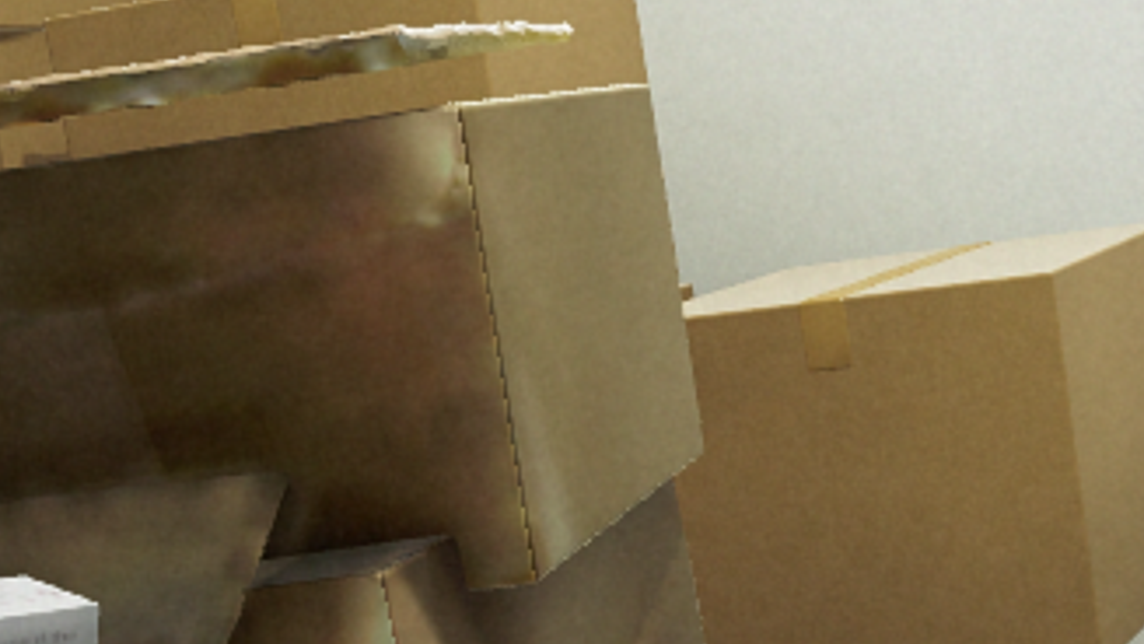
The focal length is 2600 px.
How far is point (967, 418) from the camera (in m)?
2.449
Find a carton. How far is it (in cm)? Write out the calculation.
Pixel: (292, 285)
Edges: (256, 133), (316, 552)
Apparent size = √((316 − 256)² + (552 − 133)²) = 423 px
True size ≈ 22.3 cm
Distance = focal length × true size ÷ apparent size = 2600 × 22.3 ÷ 423 = 137.1 cm
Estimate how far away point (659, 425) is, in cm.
166.7
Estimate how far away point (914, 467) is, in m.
2.479
